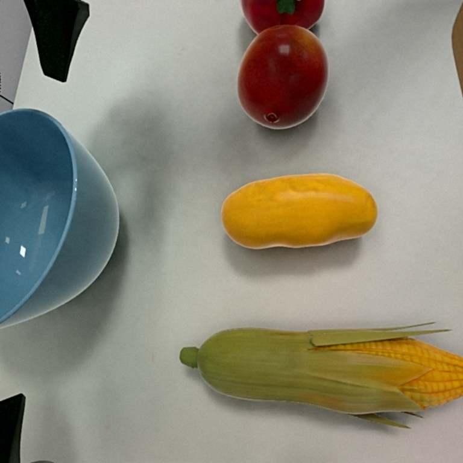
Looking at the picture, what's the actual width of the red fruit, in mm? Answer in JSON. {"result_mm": 73}
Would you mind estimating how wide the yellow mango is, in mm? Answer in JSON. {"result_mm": 55}
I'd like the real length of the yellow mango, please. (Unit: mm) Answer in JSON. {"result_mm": 112}
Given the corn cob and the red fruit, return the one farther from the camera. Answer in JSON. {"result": "red fruit"}
